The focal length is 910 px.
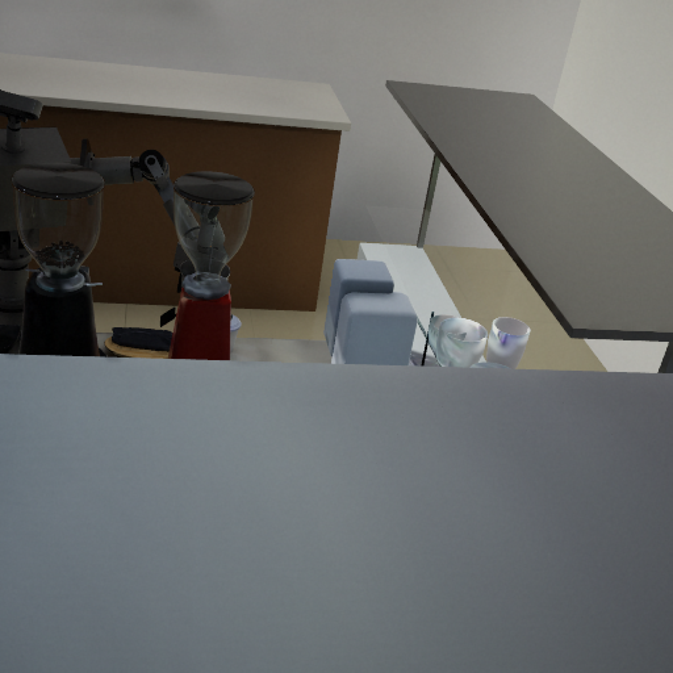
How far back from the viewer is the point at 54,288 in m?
2.115

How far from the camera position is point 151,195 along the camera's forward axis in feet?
13.669

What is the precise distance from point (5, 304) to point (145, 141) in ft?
4.583

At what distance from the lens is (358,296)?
2.043 m

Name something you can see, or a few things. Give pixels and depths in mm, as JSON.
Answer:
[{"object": "dark cloth", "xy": [141, 342], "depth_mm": 2594}, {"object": "red grinder", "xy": [212, 251], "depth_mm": 2123}, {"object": "blue-grey rounded block", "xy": [371, 304], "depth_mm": 2019}, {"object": "black coffee grinder", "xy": [66, 239], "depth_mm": 2017}]

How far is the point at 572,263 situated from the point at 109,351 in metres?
1.284

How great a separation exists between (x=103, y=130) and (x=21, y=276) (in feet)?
4.317

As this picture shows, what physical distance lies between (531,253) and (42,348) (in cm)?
118.6

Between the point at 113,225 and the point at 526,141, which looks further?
the point at 113,225

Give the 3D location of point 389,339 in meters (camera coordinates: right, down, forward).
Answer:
(0.118, 0.007, 2.019)

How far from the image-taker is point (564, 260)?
7.175 feet

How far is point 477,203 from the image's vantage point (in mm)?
2455

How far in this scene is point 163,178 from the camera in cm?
272.7

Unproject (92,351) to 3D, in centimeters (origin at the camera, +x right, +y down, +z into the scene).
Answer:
(-59.6, 3.7, 223.0)

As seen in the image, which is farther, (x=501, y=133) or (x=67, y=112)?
(x=67, y=112)

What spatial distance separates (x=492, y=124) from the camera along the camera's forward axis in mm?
3128

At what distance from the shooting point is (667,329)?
1.944m

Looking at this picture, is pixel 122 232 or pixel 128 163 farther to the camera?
pixel 122 232
